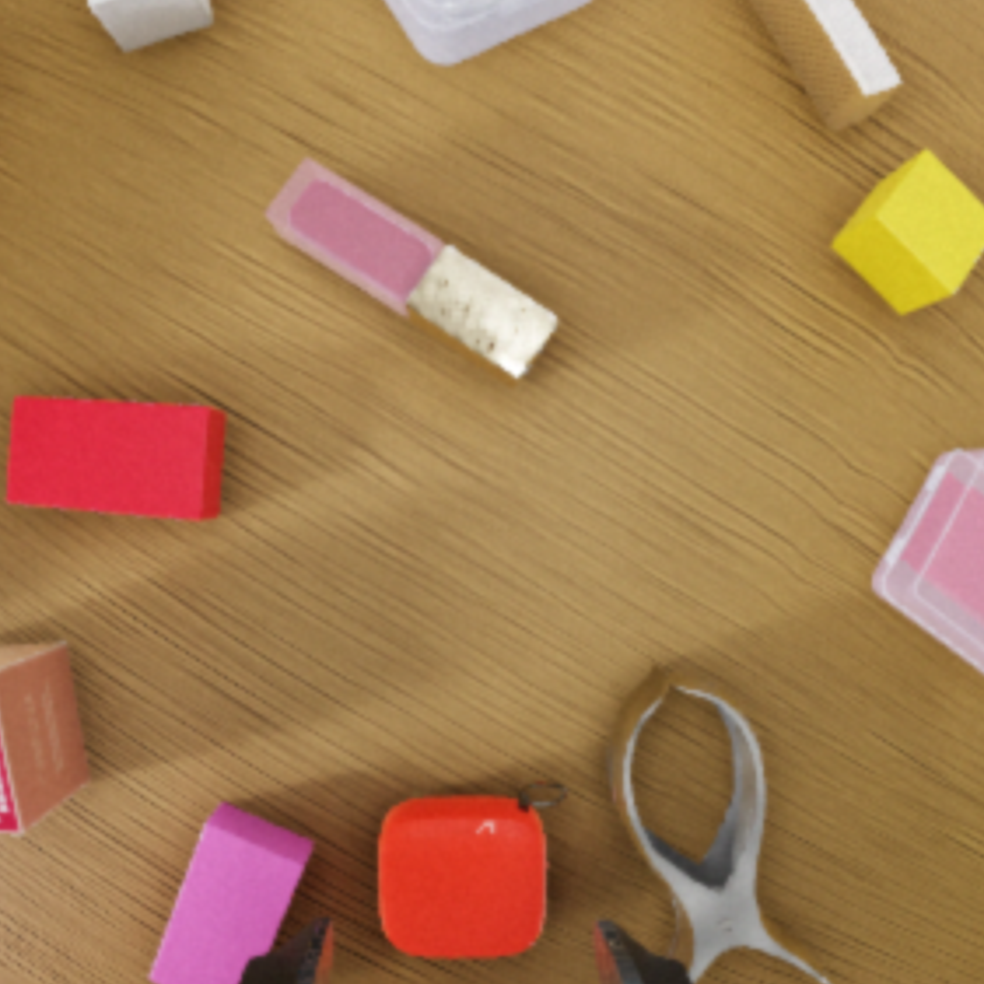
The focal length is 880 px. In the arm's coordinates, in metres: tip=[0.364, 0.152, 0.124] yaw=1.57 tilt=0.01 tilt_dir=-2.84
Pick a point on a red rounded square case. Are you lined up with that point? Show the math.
Red rounded square case: at (470, 891)
Spot straight below the gripper: (464, 879)
Offset right in the image ≈ 0.002 m
Offset up in the image ≈ -0.003 m
Image right, in the arm's axes = (cos(yaw), sin(yaw)) = (cos(1.57), sin(1.57)) = (0.001, 1.000)
Image up, in the arm's axes = (-sin(yaw), cos(yaw)) = (-1.000, 0.001)
Move = offset right × image right + offset up × image up = 0.002 × (0.001, 1.000) + (-0.003) × (-1.000, 0.001) = (0.003, 0.002) m
Goal = tip + move = (0.364, 0.152) + (0.003, 0.002) = (0.367, 0.154) m
Distance to move = √(0.003² + 0.002²) = 0.004 m
Lined up (within 0.02 m)? 0.004 < 0.02, so yes
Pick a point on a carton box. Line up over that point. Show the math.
Carton box: at (12, 747)
Spot straight below the gripper: (464, 879)
Offset right in the image ≈ -0.116 m
Offset up in the image ≈ 0.039 m
Image right, in the arm's axes = (cos(yaw), sin(yaw)) = (cos(1.57), sin(1.57)) = (0.001, 1.000)
Image up, in the arm's axes = (-sin(yaw), cos(yaw)) = (-1.000, 0.001)
Move = offset right × image right + offset up × image up = -0.116 × (0.001, 1.000) + 0.039 × (-1.000, 0.001) = (-0.039, -0.116) m
Goal = tip + move = (0.364, 0.152) + (-0.039, -0.116) = (0.325, 0.036) m
Distance to move = √((-0.039)² + (-0.116)²) = 0.122 m
Already lined up (within 0.02 m)? 0.122 ≥ 0.02, so no
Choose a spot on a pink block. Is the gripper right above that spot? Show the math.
Pink block: at (211, 919)
Spot straight below the gripper: (464, 879)
Offset right in the image ≈ -0.072 m
Offset up in the image ≈ -0.017 m
Image right, in the arm's axes = (cos(yaw), sin(yaw)) = (cos(1.57), sin(1.57)) = (0.001, 1.000)
Image up, in the arm's axes = (-sin(yaw), cos(yaw)) = (-1.000, 0.001)
Move = offset right × image right + offset up × image up = -0.072 × (0.001, 1.000) + (-0.017) × (-1.000, 0.001) = (0.017, -0.072) m
Goal = tip + move = (0.364, 0.152) + (0.017, -0.072) = (0.381, 0.080) m
Distance to move = √(0.017² + (-0.072)²) = 0.074 m
Lined up (within 0.02 m)? 0.074 ≥ 0.02, so no
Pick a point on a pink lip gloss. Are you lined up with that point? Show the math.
Pink lip gloss: at (323, 211)
Spot straight below the gripper: (464, 879)
Offset right in the image ≈ -0.037 m
Offset up in the image ≈ 0.178 m
Image right, in the arm's axes = (cos(yaw), sin(yaw)) = (cos(1.57), sin(1.57)) = (0.001, 1.000)
Image up, in the arm's axes = (-sin(yaw), cos(yaw)) = (-1.000, 0.001)
Move = offset right × image right + offset up × image up = -0.037 × (0.001, 1.000) + 0.178 × (-1.000, 0.001) = (-0.178, -0.037) m
Goal = tip + move = (0.364, 0.152) + (-0.178, -0.037) = (0.186, 0.115) m
Distance to move = √((-0.178)² + (-0.037)²) = 0.182 m
Lined up (within 0.02 m)? 0.182 ≥ 0.02, so no
